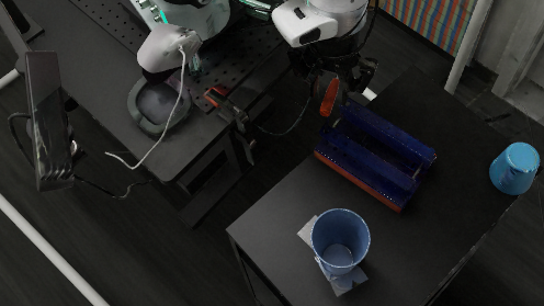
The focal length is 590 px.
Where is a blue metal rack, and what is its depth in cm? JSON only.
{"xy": [378, 168], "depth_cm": 100.5}
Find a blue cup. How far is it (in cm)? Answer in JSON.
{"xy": [339, 244], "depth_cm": 101.4}
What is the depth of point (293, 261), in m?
1.006
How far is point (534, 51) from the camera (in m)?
2.035
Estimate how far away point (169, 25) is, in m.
1.042
